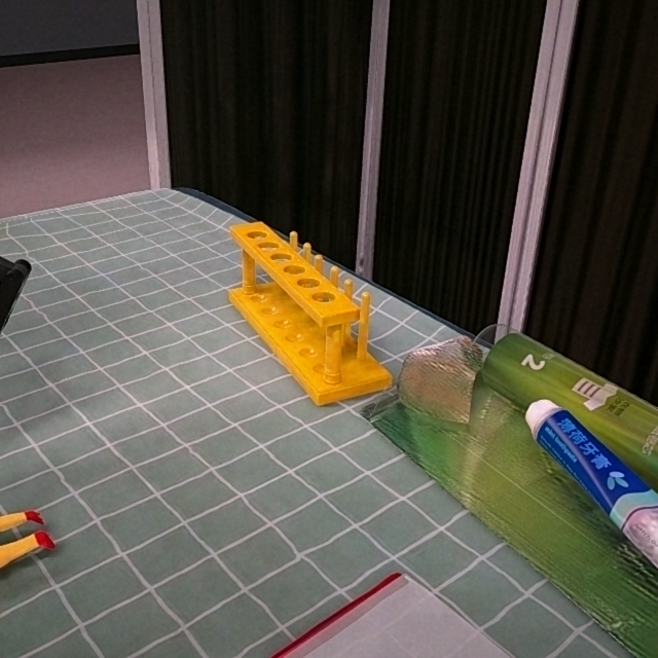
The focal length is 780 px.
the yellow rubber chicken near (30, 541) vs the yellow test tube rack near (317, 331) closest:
yellow rubber chicken
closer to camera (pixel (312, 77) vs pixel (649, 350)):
pixel (649, 350)
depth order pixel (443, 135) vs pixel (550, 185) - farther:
pixel (443, 135)
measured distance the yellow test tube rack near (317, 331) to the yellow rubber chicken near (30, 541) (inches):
14.1
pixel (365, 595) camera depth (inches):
19.3
